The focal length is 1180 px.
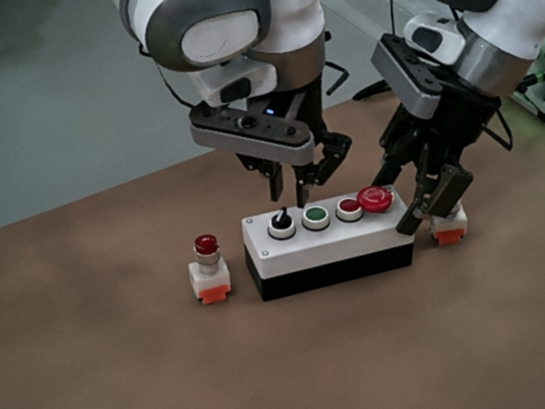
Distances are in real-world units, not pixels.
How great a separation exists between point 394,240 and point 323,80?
1.649 metres

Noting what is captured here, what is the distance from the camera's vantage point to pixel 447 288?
130.2 cm

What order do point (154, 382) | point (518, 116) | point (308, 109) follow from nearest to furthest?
point (308, 109)
point (154, 382)
point (518, 116)

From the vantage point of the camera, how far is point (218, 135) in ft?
3.592

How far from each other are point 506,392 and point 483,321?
0.100 m

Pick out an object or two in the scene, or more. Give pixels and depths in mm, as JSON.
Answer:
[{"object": "red button switch", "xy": [204, 271], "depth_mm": 1272}]

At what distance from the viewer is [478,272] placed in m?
1.320

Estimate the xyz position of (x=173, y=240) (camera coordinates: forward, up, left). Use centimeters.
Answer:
(137.8, -4.1, 11.5)

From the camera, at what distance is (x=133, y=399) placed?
119.4 centimetres

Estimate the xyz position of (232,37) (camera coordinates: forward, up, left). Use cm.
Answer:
(101.0, 14.3, 3.4)

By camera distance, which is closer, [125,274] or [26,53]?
[125,274]

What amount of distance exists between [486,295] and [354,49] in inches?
70.34

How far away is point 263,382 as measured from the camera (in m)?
1.205

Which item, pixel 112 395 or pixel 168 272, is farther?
pixel 168 272

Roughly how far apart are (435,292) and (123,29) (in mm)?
1989

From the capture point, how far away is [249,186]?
144.9cm

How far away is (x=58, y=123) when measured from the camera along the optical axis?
2.803 m

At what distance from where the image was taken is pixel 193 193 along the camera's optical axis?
1.443m
